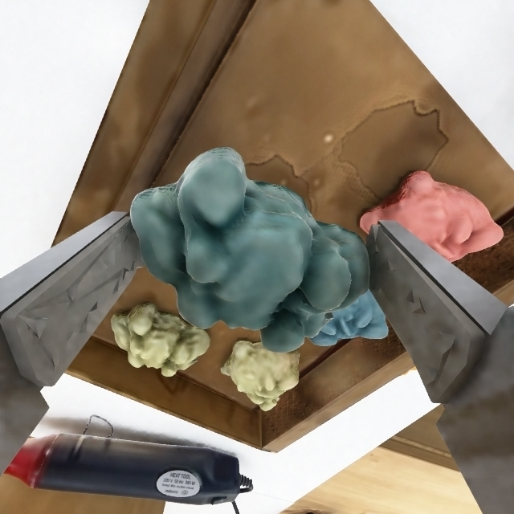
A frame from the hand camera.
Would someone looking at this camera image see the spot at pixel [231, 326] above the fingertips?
No.
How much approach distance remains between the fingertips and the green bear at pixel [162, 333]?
It's 4.6 cm.
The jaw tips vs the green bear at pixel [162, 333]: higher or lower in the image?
The jaw tips are higher in the image.
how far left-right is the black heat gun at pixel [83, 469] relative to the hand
15.9 cm left, approximately.
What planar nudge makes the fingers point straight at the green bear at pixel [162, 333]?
Slide 5.4 cm left and 8.1 cm down.
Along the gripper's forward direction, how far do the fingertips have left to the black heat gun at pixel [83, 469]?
5.0 cm in the pointing direction.
